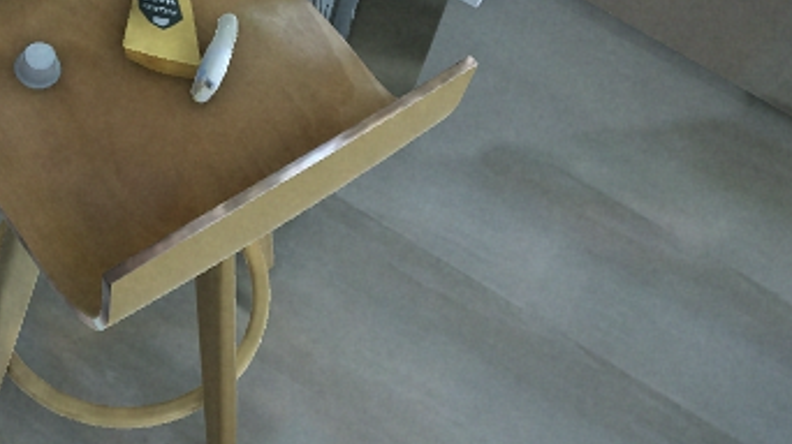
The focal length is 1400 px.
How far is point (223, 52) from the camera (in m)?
1.18
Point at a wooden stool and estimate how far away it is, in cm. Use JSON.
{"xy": [100, 225], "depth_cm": 112.3}
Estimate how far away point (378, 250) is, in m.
1.82
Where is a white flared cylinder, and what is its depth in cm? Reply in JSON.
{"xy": [40, 58], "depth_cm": 116.8}
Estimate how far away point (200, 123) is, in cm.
118.7
